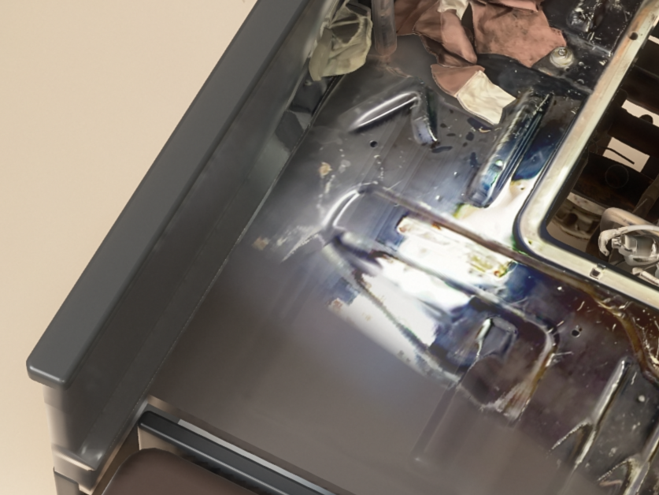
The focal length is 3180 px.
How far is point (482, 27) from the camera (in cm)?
449.9
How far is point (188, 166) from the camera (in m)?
4.038
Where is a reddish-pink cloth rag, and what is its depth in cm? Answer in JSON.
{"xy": [519, 27], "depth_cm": 451.9}
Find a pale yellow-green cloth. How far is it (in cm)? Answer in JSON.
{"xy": [345, 36], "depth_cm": 436.3}
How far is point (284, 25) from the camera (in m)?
4.145
